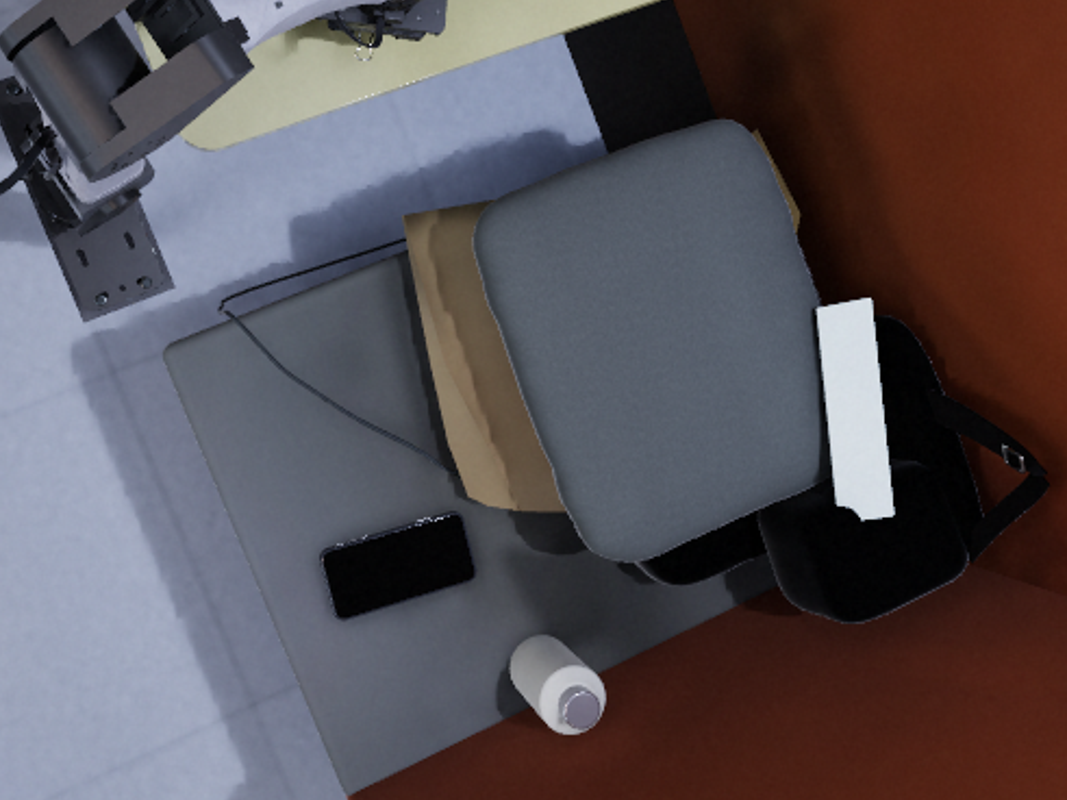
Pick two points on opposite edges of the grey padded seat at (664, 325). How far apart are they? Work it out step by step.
True size: about 38.8 cm
Edge pixels: (602, 156), (735, 519)
Size in pixels = sqrt((735 - 602)^2 + (519 - 156)^2) = 387 px
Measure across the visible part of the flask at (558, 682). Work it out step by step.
True size: about 7.0 cm
Edge pixels: (532, 708), (580, 661)
Size in pixels = sqrt((580 - 532)^2 + (708 - 661)^2) = 67 px
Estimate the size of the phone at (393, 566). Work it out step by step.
True size: about 16.3 cm
Edge pixels: (326, 586), (468, 544)
Size in pixels = sqrt((468 - 326)^2 + (586 - 544)^2) = 148 px
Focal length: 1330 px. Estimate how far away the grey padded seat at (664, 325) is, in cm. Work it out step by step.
Distance from the camera = focal length * true size / size in pixels = 1330 * 38.8 / 387 = 133.3 cm
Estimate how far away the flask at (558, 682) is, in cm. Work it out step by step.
Distance from the camera = focal length * true size / size in pixels = 1330 * 7.0 / 67 = 139.0 cm
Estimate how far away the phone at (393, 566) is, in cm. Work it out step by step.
Distance from the camera = focal length * true size / size in pixels = 1330 * 16.3 / 148 = 146.5 cm
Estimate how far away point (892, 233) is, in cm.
131.8
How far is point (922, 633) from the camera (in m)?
1.315
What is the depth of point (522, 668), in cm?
145.5
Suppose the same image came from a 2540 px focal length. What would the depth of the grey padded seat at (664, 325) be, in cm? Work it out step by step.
Distance from the camera = focal length * true size / size in pixels = 2540 * 38.8 / 387 = 254.7 cm
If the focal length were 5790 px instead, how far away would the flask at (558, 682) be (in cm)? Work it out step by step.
Distance from the camera = focal length * true size / size in pixels = 5790 * 7.0 / 67 = 604.9 cm
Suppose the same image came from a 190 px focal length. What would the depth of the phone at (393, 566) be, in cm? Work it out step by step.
Distance from the camera = focal length * true size / size in pixels = 190 * 16.3 / 148 = 20.9 cm
